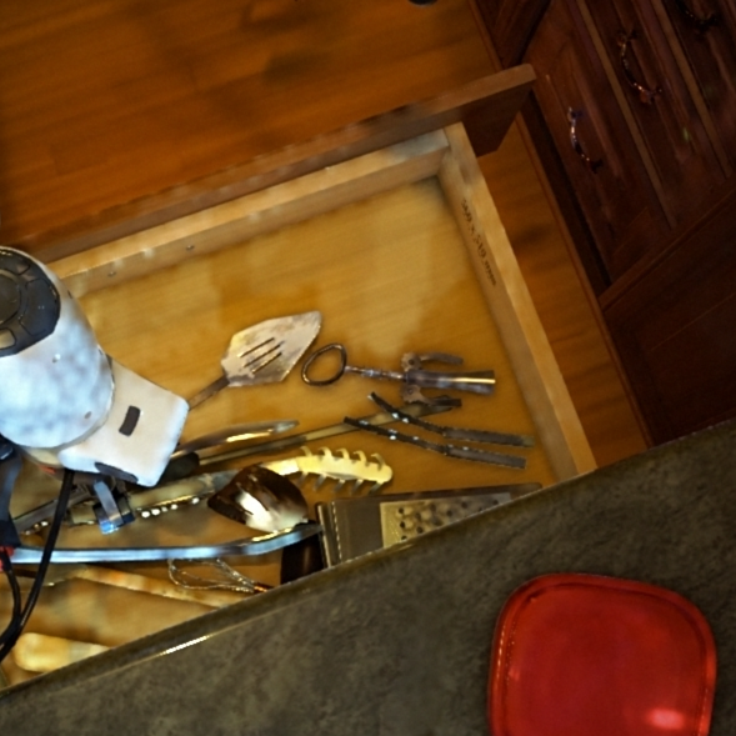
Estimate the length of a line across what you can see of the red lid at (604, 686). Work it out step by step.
Physical span ~ 16.5 cm
Edges: (490, 671), (713, 701)
Span in the image = sqrt((713 - 490)**2 + (701 - 671)**2) = 225 px
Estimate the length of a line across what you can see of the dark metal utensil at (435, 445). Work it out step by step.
Physical span ~ 16.3 cm
Edges: (348, 425), (526, 466)
Span in the image = sqrt((526 - 348)**2 + (466 - 425)**2) = 183 px
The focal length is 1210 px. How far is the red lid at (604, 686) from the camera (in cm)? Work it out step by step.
Distance from the camera = focal length * physical span / span in the image = 1210 * 16.5 / 225 = 88.7 cm
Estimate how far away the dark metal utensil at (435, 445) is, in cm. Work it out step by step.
Distance from the camera = focal length * physical span / span in the image = 1210 * 16.3 / 183 = 107.8 cm
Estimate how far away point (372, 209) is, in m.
1.114
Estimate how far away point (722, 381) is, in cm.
147.7
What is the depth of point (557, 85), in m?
1.728
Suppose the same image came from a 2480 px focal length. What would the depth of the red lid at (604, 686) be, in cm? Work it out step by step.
Distance from the camera = focal length * physical span / span in the image = 2480 * 16.5 / 225 = 181.9 cm
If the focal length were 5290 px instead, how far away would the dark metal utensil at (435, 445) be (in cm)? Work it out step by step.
Distance from the camera = focal length * physical span / span in the image = 5290 * 16.3 / 183 = 471.2 cm
